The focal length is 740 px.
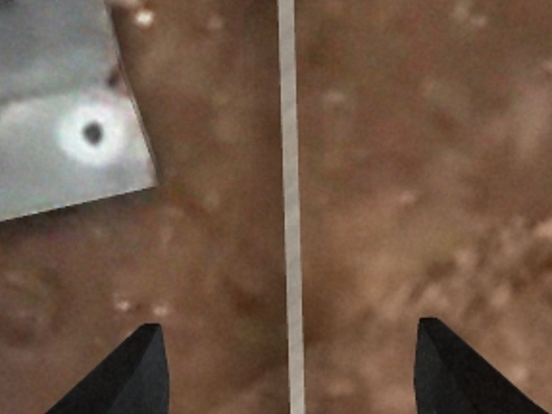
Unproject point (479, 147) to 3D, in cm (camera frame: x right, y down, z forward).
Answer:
(4.6, -1.3, 16.5)

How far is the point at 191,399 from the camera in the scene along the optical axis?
0.573ft

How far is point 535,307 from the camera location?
17.0 cm

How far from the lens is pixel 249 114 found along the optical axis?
0.17 m

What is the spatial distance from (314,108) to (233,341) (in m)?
0.06

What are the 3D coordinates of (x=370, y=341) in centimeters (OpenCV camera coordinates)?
(2.2, 3.2, 17.2)

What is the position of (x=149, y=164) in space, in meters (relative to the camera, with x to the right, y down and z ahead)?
(-0.028, -0.009, 0.162)

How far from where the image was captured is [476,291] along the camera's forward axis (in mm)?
170

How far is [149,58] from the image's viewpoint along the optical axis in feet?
0.54

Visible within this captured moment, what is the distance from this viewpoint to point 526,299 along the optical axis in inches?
6.68

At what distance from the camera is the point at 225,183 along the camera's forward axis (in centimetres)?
16.8

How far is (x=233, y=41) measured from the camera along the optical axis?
0.536 ft

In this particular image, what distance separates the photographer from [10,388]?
0.17 meters
